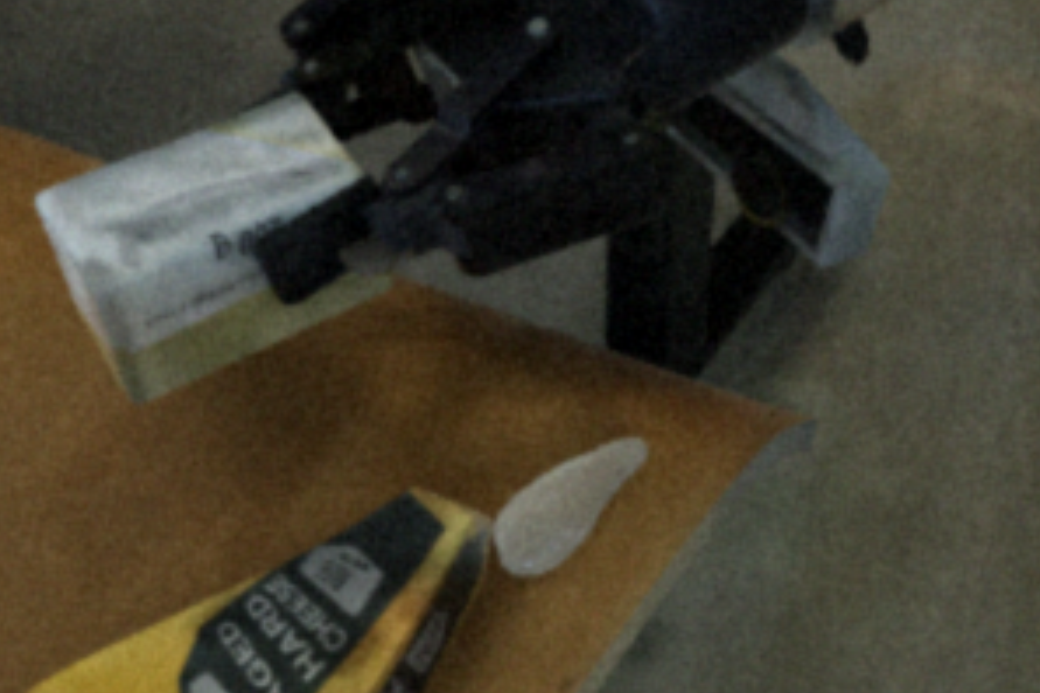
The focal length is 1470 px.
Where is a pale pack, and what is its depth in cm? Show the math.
Position in the image: (117, 236)
Edge pixels: (77, 303), (328, 199)
Size in the image = √((328 − 77)² + (303 − 199)²) = 272 px
Real size ≈ 7.1 cm
Distance from the camera = focal length × real size / size in the image = 1470 × 7.1 / 272 = 38.4 cm
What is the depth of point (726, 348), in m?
1.36
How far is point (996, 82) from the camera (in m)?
1.73
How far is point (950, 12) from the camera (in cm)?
185.9
